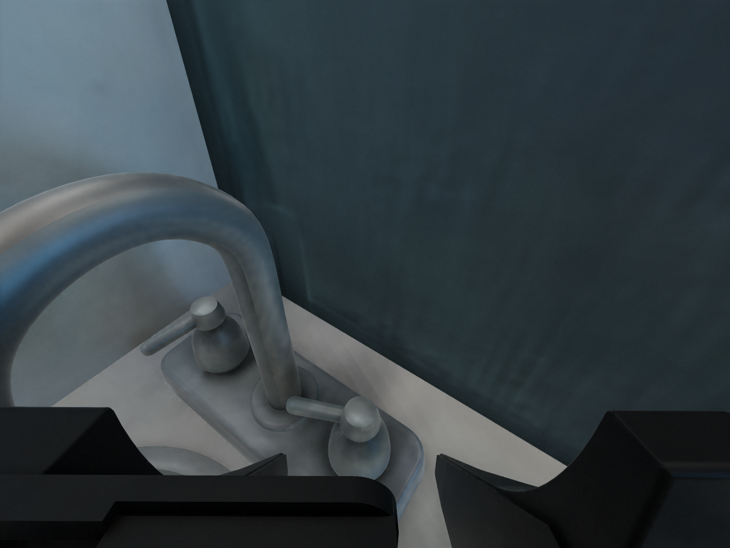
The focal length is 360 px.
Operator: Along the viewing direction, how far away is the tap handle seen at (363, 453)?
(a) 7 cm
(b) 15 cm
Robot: (b)
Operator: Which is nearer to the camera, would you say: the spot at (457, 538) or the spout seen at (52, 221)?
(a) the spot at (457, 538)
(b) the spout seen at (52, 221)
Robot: (b)
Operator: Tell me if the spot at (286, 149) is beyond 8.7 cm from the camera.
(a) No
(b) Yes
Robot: (b)
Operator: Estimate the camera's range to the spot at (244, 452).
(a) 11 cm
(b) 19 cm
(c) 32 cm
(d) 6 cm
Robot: (b)
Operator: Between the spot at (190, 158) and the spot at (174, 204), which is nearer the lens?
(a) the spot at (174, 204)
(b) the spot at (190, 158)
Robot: (a)
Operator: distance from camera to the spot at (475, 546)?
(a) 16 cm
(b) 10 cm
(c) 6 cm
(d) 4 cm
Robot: (b)
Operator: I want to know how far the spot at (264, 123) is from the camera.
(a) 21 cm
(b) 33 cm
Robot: (a)
